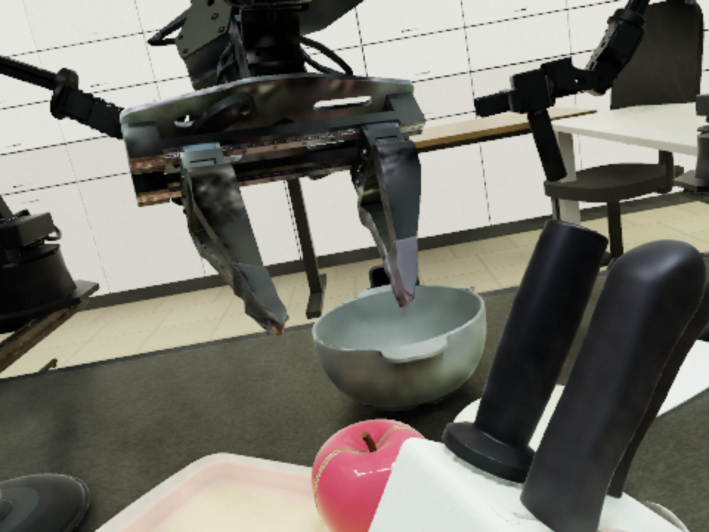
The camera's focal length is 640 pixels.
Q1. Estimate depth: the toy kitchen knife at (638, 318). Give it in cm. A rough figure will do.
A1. 11

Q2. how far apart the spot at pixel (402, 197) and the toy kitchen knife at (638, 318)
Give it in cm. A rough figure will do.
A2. 20

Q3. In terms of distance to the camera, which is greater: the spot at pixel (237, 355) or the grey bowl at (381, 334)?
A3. spot at pixel (237, 355)

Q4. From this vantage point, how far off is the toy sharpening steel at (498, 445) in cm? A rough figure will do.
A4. 13

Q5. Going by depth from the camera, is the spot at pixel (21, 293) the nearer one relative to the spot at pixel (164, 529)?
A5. no

